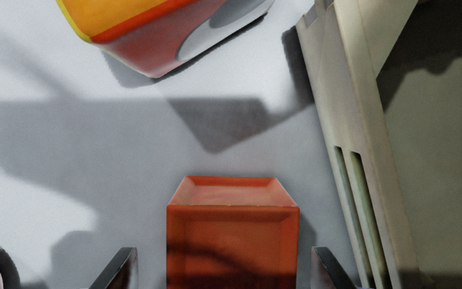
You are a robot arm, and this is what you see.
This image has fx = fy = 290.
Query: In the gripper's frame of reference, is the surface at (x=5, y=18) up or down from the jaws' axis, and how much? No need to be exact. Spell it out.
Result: Twelve centimetres up.
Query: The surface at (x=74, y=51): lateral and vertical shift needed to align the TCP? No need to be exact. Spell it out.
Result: Eight centimetres to the left and ten centimetres up.
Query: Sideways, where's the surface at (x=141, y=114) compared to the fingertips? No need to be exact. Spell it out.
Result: Five centimetres to the left.
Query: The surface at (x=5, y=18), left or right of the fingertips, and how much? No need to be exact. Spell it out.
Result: Twelve centimetres to the left.
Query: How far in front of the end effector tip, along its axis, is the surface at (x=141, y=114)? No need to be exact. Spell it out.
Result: Three centimetres.
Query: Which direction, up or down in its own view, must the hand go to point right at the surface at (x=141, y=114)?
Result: Up.
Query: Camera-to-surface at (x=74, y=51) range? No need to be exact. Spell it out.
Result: Sixteen centimetres.
